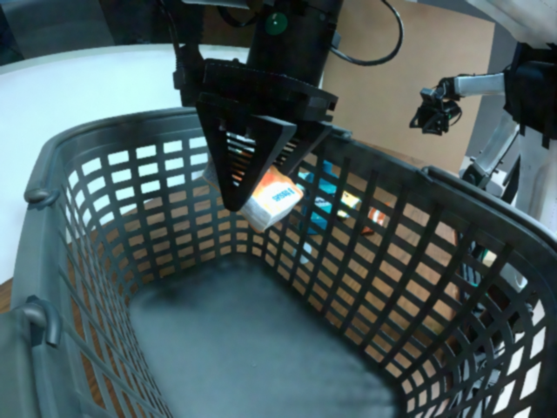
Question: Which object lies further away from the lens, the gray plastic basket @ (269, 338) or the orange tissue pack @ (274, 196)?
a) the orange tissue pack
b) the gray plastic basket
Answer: b)

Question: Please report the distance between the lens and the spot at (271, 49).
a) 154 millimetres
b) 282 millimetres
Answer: a)

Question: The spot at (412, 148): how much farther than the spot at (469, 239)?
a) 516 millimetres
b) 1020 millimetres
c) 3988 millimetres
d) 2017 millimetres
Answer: b)

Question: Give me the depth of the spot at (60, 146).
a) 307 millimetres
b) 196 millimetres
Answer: b)

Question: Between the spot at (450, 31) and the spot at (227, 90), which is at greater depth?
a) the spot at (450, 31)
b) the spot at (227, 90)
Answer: a)

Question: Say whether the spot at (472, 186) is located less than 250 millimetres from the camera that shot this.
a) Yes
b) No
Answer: a)

